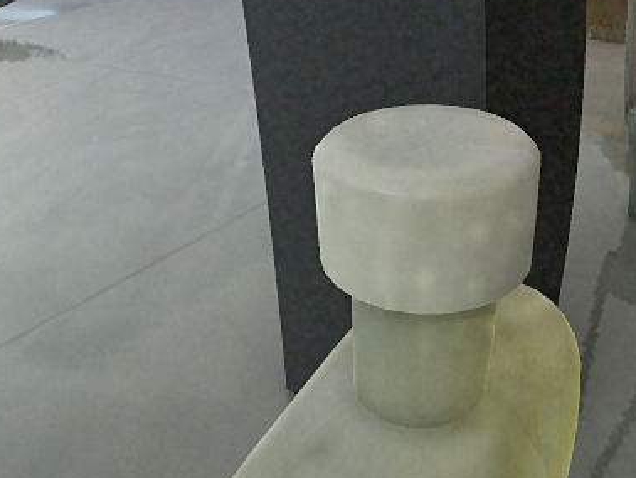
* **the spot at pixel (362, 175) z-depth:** 0.088 metres
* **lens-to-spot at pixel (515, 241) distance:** 0.091 metres
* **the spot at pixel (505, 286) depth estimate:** 0.094 metres
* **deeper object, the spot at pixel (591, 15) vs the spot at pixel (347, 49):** the spot at pixel (591, 15)
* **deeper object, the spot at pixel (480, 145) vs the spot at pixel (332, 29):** the spot at pixel (332, 29)
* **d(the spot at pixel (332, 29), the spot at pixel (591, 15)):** 1.162 metres
